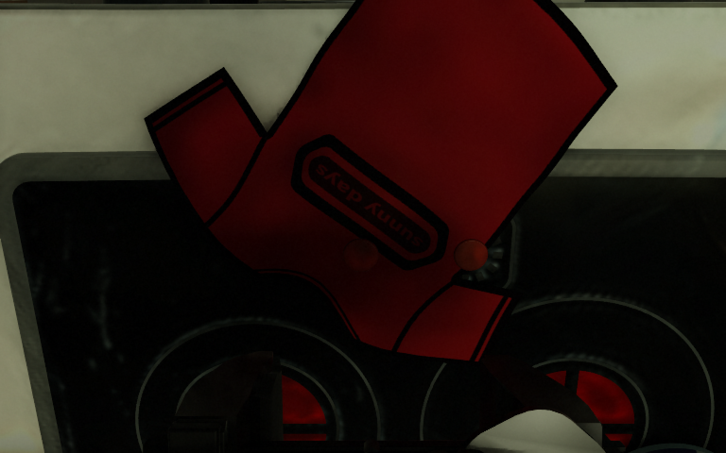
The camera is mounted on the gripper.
depth from camera for the spot at pixel (387, 87)
(in millimeters)
Answer: 200
From this vantage point, how far off is the spot at pixel (95, 13)? (in millimeters)
Answer: 195
Where along the depth axis is the spot at pixel (377, 348), counting from the camera? (in millimeters)
Answer: 228
At what distance from the camera does the spot at pixel (143, 229) appear? (in millimeters)
Answer: 214
the spot at pixel (149, 13) vs the spot at pixel (626, 368), which is further away
Answer: spot at pixel (626, 368)
